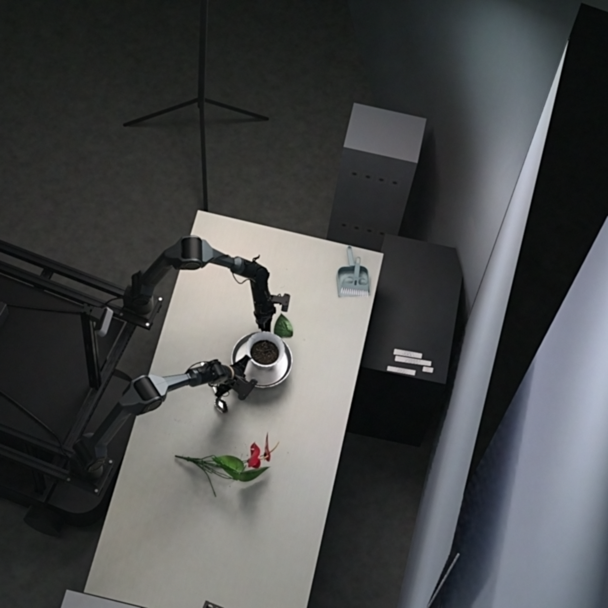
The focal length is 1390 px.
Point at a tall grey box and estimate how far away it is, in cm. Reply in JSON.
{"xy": [381, 163], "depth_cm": 499.8}
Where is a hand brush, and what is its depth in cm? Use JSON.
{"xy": [355, 287], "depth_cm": 470.9}
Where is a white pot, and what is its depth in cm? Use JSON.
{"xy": [272, 338], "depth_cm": 446.5}
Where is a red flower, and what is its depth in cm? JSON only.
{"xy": [231, 467], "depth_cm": 427.9}
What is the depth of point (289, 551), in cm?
426.2
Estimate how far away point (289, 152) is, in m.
5.87
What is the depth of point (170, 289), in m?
5.51
